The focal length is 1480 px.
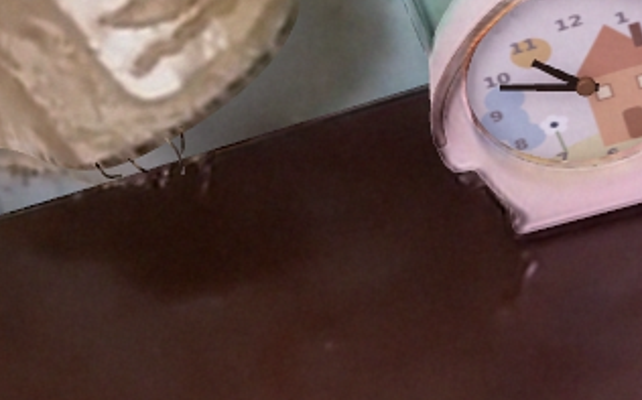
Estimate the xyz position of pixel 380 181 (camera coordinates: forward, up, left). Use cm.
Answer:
(62.5, 0.8, -2.5)

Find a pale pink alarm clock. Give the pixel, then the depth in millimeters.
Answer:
(565, 100), 534 millimeters

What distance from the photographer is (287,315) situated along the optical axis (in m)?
0.590

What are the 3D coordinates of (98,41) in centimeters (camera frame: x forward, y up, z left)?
(56.2, 6.0, 8.5)

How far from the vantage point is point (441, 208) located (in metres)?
0.600

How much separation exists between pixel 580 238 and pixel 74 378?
21.5 cm

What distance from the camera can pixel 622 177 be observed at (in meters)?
0.554

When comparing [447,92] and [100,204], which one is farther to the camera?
[100,204]

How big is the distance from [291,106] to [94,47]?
0.612 ft

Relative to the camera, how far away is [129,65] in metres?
0.572

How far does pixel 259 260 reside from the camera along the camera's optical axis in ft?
2.031

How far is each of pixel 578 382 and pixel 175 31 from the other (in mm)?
199

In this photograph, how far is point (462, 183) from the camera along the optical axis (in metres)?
0.606

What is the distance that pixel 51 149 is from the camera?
2.055 feet

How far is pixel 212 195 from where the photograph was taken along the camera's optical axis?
2.165ft
